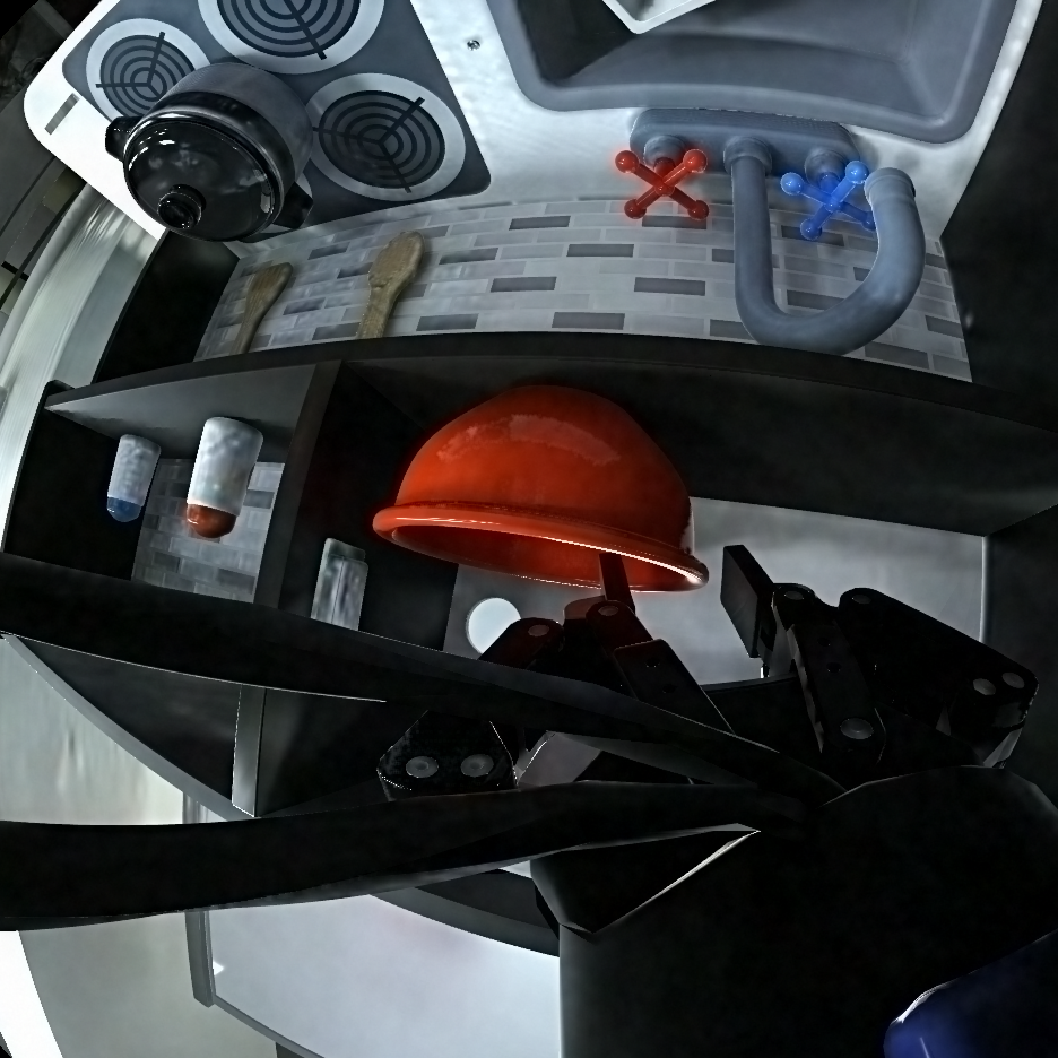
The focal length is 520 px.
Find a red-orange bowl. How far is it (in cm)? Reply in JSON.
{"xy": [523, 477], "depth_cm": 12.3}
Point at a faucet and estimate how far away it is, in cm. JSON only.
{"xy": [800, 334], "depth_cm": 16.2}
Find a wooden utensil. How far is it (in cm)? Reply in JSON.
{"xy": [405, 259], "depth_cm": 31.0}
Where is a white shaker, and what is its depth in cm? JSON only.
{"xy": [224, 440], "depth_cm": 21.9}
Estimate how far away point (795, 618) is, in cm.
11.4
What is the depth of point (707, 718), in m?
0.080
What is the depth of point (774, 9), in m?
0.166
